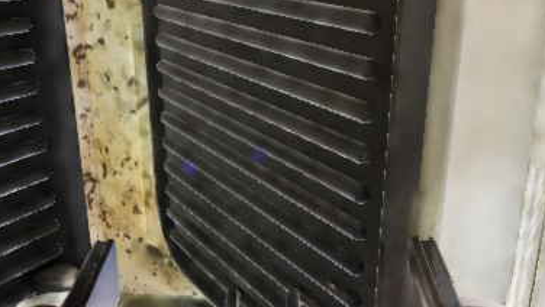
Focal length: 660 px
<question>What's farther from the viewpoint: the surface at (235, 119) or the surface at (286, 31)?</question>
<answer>surface at (235, 119)</answer>
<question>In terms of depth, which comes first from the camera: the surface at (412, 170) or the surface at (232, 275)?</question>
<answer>surface at (412, 170)</answer>
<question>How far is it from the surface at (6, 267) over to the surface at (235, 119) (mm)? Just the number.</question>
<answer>147</answer>
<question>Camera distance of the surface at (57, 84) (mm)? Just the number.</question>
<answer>356</answer>
